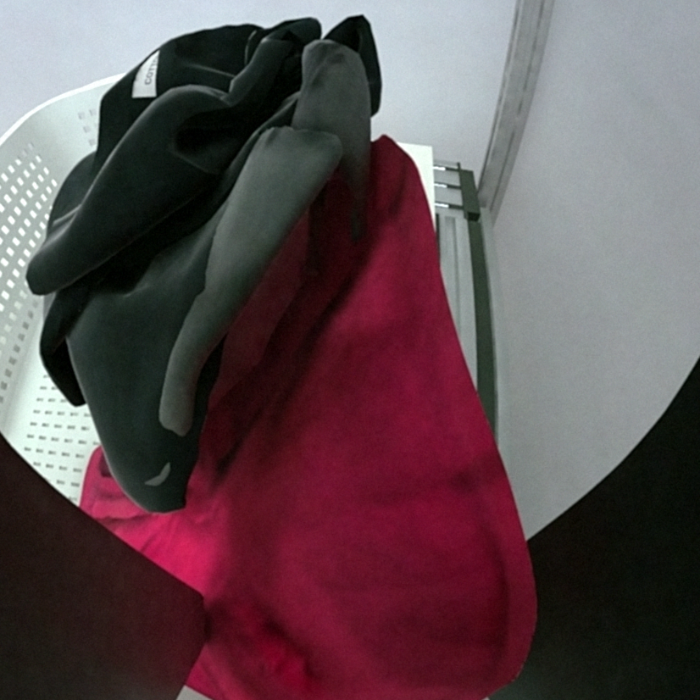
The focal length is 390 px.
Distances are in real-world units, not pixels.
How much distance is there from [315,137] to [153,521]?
0.433 ft

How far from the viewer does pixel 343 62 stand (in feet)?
0.23

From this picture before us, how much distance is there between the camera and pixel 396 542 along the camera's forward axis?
1.84 inches

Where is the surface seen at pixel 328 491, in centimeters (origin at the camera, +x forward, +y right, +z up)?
(6.3, -0.3, -2.4)

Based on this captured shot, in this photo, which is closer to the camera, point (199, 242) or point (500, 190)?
point (199, 242)

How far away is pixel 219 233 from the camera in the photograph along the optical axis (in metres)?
0.08

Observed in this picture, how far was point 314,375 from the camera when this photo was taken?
0.09 metres

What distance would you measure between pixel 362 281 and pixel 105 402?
0.265ft

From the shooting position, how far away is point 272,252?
62mm

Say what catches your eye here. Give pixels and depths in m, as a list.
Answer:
- white plastic basket (63,125): 0.219 m

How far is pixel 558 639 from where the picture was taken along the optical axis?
0.04m

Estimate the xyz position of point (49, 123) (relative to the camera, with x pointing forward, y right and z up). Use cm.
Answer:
(21.0, -24.2, 18.2)

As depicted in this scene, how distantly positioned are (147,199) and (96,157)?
94 mm

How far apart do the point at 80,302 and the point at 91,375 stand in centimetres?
3.2

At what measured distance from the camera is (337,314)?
88 millimetres

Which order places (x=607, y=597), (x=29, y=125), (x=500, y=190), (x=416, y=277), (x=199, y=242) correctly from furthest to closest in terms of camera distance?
1. (x=500, y=190)
2. (x=29, y=125)
3. (x=199, y=242)
4. (x=416, y=277)
5. (x=607, y=597)

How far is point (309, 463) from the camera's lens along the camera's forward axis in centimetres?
6.9

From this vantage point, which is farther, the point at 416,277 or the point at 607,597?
the point at 416,277
